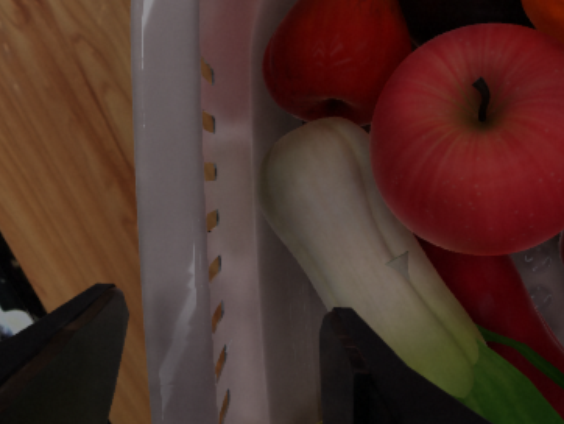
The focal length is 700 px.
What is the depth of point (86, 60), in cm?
31.4
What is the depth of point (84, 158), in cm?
31.8
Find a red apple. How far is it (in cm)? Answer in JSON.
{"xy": [538, 134], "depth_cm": 20.6}
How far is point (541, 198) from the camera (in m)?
0.21
